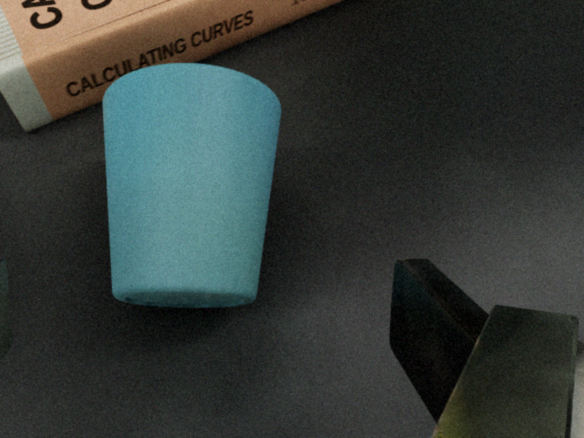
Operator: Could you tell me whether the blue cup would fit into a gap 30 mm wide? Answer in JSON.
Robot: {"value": false}
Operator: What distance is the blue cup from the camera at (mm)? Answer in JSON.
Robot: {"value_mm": 170}
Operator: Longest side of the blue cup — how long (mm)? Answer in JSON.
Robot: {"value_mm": 96}
